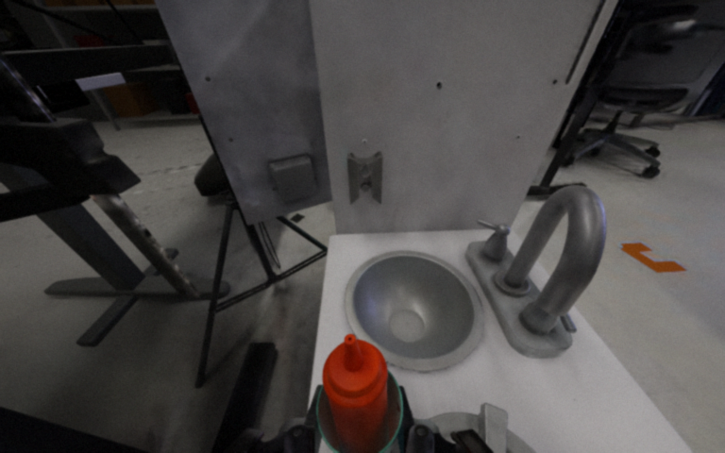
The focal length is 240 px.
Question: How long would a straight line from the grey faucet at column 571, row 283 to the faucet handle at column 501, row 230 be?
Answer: 144 millimetres.

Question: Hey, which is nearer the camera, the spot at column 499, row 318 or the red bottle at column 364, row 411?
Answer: The red bottle at column 364, row 411.

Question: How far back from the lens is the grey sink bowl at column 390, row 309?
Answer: 351 millimetres.

